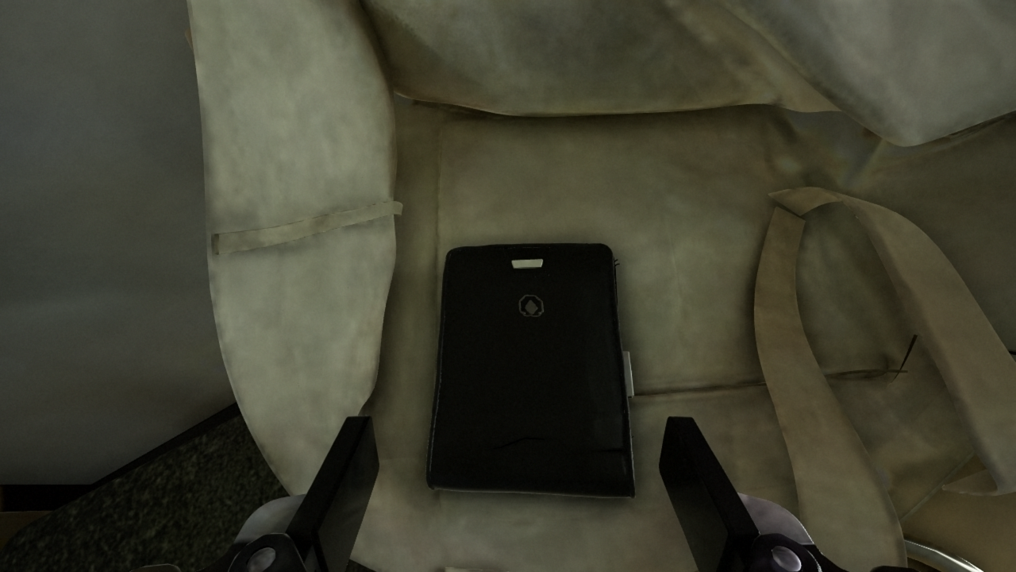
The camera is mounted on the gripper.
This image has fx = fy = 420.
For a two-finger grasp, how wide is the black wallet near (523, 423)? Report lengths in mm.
86

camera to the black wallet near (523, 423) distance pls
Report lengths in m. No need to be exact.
0.17

